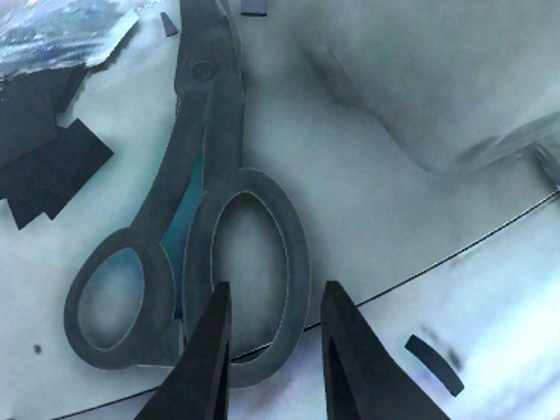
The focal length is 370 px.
Please estimate the fingertips' distance from the surface at x=252, y=60.
Options: 10.8 centimeters | 5.5 centimeters | 2.8 centimeters
=> 10.8 centimeters
Which direction and how far sideways to align the fingertips with the large dark grey scissors @ x=196, y=106?
Options: right 2.9 centimeters | left 2.9 centimeters
=> left 2.9 centimeters
Tell me how much farther the gripper must advance to line up with the large dark grey scissors @ x=196, y=106.
Options: 7.0 centimeters | 4.0 centimeters | 21.3 centimeters | 12.2 centimeters
=> 7.0 centimeters
aim check on the surface at x=504, y=38, tolerance 4.1 centimeters
Options: Yes | No
=> No
